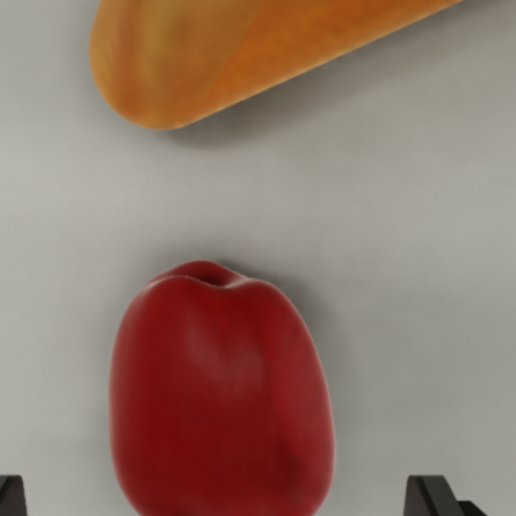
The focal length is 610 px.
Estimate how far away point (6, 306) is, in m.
0.192
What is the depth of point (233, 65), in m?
0.123
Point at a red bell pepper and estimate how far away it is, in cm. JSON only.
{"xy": [225, 377], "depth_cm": 13.8}
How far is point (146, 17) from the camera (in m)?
0.120
